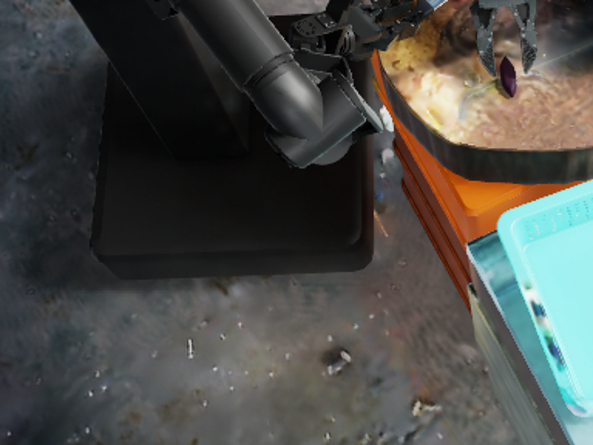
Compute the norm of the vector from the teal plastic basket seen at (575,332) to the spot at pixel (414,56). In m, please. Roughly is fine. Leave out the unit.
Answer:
0.6
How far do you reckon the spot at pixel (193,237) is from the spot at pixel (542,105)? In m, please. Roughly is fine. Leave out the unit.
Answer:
0.9
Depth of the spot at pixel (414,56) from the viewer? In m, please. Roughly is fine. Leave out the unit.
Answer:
2.0
